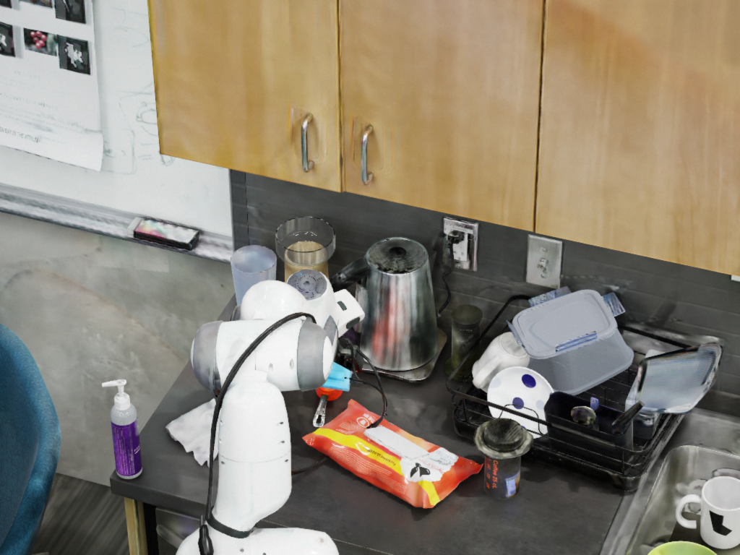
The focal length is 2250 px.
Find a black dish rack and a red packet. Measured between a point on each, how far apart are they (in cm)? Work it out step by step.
Black dish rack: at (478, 405), depth ≈ 411.1 cm
Red packet: at (392, 470), depth ≈ 396.5 cm
Offset in the image plane ≈ 19.2 cm
Depth offset = 411.1 − 396.5 = 14.6 cm
Distance = √(offset in the image plane² + depth offset²) = √(19.2² + 14.6²) = 24.1 cm
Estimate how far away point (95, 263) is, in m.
4.83
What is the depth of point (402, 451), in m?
3.98
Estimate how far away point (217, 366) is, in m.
3.42
